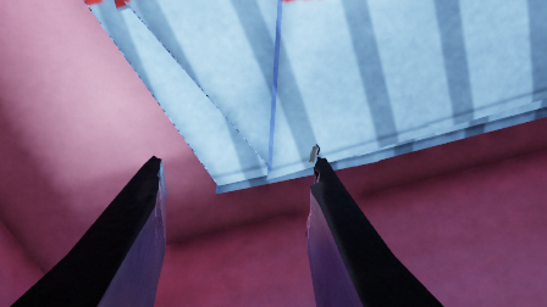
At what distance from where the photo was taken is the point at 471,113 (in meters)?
0.215

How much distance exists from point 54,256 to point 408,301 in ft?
0.689

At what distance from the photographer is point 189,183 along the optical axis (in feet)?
0.848

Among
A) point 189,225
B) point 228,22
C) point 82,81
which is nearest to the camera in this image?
point 228,22

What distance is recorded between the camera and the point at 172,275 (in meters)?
0.268

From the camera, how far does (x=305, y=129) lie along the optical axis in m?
0.212

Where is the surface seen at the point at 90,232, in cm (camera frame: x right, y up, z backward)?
(-3.4, -1.5, -12.0)

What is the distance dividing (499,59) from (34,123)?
0.528ft

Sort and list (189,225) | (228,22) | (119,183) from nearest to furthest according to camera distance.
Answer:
(228,22) → (119,183) → (189,225)

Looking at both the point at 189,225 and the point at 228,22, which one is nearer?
the point at 228,22

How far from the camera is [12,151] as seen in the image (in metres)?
0.239

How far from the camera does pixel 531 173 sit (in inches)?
10.19

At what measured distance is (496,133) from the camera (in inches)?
10.12

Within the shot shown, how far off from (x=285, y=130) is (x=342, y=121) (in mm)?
19

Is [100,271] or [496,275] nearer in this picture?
[100,271]

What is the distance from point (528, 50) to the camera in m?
0.200

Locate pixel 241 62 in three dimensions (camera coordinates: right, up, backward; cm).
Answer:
(-1.0, 2.8, -19.8)

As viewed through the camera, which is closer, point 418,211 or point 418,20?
point 418,20

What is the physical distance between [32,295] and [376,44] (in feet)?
0.412

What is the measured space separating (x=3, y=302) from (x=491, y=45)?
0.658 ft

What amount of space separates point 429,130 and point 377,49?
0.040m

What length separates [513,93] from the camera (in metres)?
0.210

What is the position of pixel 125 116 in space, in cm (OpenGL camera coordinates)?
(-5.4, 1.4, -23.3)
